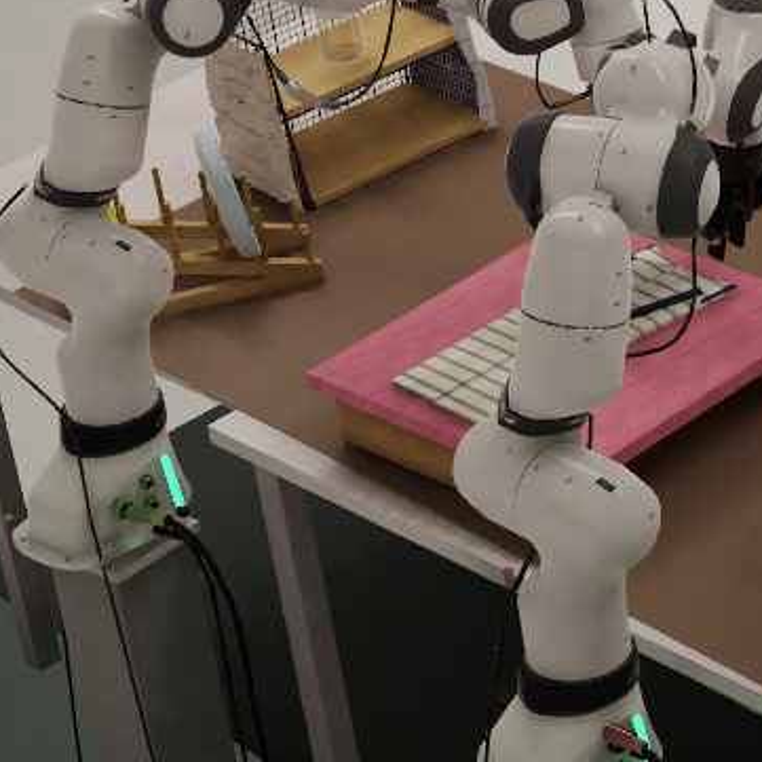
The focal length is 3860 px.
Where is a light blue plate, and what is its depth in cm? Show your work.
Position in the image: (248, 243)
Opposite edges: (199, 128), (250, 257)
Size in the image = √((250 - 199)² + (257 - 128)²) = 139 px
Actual size ≈ 17.3 cm
Distance from the camera = focal length · actual size / size in the image = 3860 · 17.3 / 139 = 480.4 cm
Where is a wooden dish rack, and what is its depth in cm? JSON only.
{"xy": [281, 237], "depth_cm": 496.2}
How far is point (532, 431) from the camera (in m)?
3.876
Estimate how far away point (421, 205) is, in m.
5.030
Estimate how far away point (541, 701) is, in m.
3.960
